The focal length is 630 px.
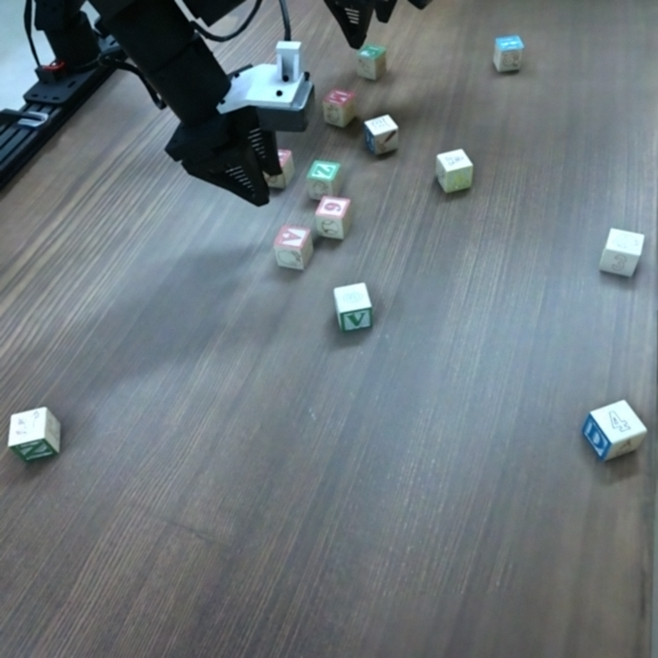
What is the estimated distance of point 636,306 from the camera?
0.579m

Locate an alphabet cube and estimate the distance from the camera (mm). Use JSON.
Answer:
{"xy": [345, 109], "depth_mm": 778}

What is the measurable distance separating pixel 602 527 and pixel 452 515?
10.7cm

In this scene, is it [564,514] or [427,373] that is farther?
[427,373]

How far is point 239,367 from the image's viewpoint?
57.8 centimetres

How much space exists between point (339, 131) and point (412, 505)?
49.1 cm

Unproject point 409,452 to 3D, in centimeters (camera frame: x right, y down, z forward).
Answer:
(6.5, 9.9, 51.1)

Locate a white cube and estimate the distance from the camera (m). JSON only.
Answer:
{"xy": [379, 141], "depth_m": 0.737}

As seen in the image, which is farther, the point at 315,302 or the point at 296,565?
the point at 315,302

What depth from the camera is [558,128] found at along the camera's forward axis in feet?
2.466

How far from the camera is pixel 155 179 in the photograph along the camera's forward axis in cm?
76.3

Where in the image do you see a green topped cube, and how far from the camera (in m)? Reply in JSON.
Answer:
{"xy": [324, 182], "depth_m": 0.689}

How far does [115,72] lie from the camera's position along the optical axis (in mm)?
930

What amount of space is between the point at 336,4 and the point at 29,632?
719mm

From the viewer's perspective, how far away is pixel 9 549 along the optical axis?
0.491m

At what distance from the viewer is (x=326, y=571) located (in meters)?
0.459

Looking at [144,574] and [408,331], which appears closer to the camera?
[144,574]

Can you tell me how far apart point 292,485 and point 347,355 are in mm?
132

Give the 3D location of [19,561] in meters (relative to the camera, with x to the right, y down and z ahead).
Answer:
(-0.236, 0.178, 0.484)

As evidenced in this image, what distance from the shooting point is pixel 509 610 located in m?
0.431
